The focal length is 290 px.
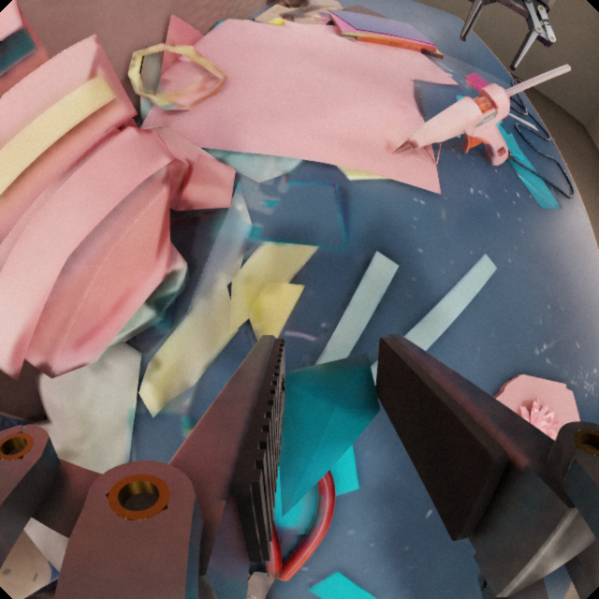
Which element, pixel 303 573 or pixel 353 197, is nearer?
pixel 303 573

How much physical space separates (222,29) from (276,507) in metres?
0.568

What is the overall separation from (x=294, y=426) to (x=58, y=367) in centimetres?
10.7

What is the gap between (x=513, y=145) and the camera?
0.259m

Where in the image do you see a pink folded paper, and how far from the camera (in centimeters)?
[57,318], 9.1 centimeters

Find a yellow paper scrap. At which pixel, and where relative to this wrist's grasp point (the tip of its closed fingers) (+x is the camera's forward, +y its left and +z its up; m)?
(264, 314), offset (0.085, 0.032, 0.013)

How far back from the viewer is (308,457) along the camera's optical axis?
0.084 m

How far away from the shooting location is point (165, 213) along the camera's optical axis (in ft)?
0.433

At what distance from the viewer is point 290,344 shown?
17.3cm

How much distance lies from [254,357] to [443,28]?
92.4 cm

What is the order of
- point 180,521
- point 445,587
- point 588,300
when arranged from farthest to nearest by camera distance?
point 588,300 > point 445,587 > point 180,521

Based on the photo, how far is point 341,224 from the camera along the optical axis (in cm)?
20.3

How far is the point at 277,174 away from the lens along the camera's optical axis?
214 millimetres

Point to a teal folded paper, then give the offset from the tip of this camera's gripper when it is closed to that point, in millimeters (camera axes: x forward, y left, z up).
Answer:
(342,397), offset (-1, -3, -10)

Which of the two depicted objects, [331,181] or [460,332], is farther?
[331,181]

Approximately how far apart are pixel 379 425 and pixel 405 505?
2.41 inches

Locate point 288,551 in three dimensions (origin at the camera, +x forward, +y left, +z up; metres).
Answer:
(0.129, 0.007, -0.157)

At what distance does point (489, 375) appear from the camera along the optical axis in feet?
0.561

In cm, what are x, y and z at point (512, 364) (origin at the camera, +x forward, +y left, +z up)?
(17.4, -16.4, -5.0)

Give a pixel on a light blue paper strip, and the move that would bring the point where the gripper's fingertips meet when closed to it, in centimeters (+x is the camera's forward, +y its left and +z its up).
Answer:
(359, 305), offset (9.0, -2.8, 1.8)

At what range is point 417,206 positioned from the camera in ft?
0.701
